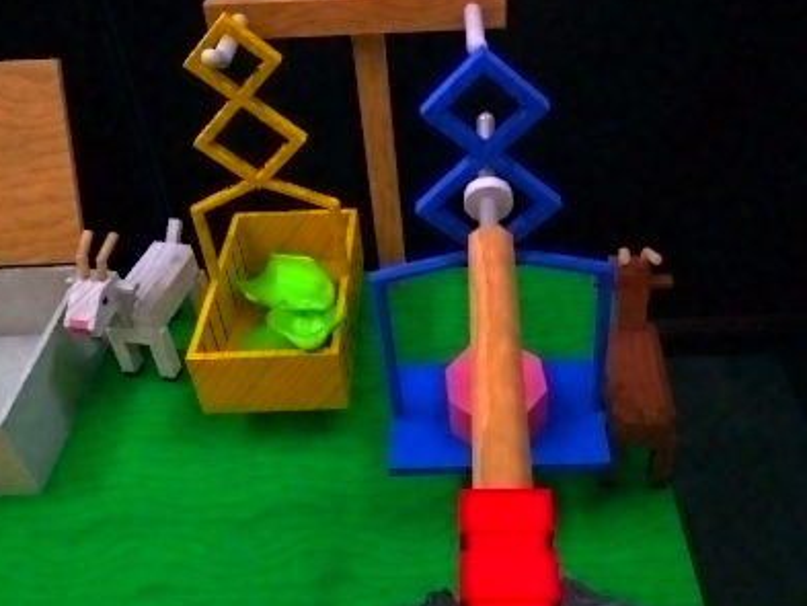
Q1. Measure the sideways offset of the toy corn leaf @ (317,286) from the jaws. (Unit: m) A rough figure will do. Leave out the unit. Use signs: + is right.
A1. -0.07

Q2. Project the fingertip-to-toy corn leaf @ (317,286) vector onto the approach axis: how long is it (m)? A rough figure will do. Leave out the unit.
A2. 0.22

Q3. With respect to the gripper, is the basket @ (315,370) located on the left or on the right?
A3. left

Q4. Say whether the white goat @ (157,278) is left of the gripper. Write 1 for yes and 0 for no.
A4. 1

Q5. Determine if the end effector, advanced 0.067 m along its pointing direction, would still be short of the basket. Write 1 for yes and 0 for no.
A5. 1

